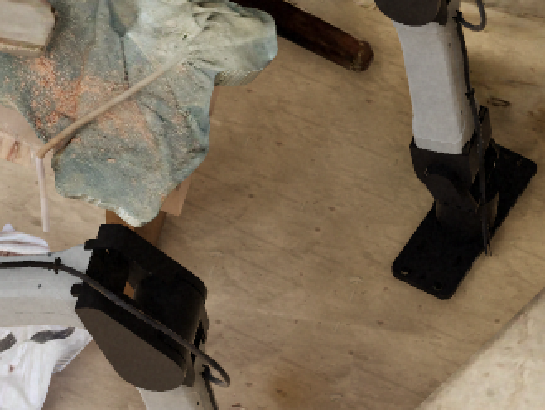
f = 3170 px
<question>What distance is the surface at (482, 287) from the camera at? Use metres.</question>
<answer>3.23 m from the camera.</answer>
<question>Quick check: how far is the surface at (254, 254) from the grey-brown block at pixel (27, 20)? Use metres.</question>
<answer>Best guess: 0.38 m.</answer>
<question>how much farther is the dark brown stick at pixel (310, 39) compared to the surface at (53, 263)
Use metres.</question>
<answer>Around 0.68 m deeper.</answer>
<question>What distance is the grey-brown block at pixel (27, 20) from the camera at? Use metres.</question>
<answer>It's roughly 3.04 m from the lens.</answer>
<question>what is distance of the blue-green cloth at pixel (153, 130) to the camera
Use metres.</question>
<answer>About 3.01 m.</answer>
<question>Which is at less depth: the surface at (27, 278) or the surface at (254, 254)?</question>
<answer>Looks like the surface at (27, 278).</answer>
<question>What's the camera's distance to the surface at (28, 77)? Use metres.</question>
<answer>Estimated at 3.03 m.</answer>
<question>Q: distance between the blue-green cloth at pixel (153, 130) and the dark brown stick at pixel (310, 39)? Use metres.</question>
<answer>About 0.42 m, straight-line.</answer>
